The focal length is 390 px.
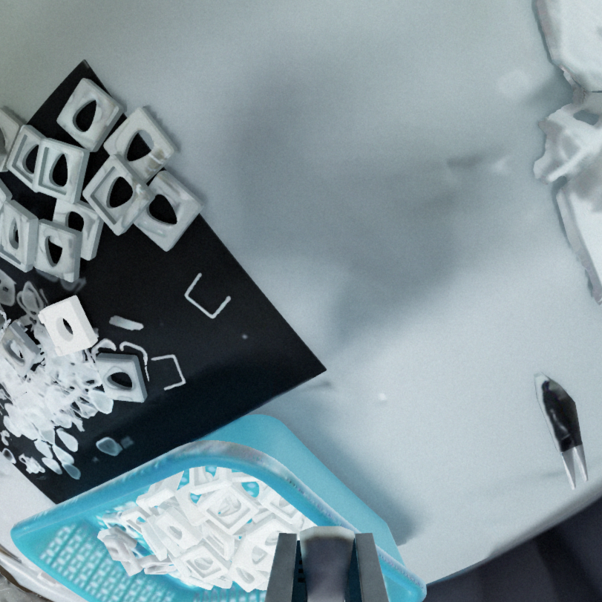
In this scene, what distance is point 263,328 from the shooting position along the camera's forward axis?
0.20 m

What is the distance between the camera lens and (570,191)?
0.15 meters

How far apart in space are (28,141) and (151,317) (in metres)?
0.12

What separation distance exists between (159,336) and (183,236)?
0.06 meters

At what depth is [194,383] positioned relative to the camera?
217mm

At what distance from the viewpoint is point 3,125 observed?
6.21 inches

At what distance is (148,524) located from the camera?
252mm

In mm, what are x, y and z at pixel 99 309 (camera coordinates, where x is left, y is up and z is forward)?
(115, -5, 203)

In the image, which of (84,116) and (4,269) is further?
(4,269)

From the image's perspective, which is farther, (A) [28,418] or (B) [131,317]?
(A) [28,418]

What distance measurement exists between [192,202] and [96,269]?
0.07m

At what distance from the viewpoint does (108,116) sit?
0.16 m

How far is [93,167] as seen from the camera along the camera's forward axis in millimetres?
173

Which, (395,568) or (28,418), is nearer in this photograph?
(395,568)

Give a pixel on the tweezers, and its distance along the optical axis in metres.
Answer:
(559, 416), 0.216 metres

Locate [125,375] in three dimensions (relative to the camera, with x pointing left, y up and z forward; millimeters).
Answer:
(107, -46, 218)

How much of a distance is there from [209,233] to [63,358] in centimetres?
13.1

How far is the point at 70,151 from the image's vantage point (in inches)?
6.11
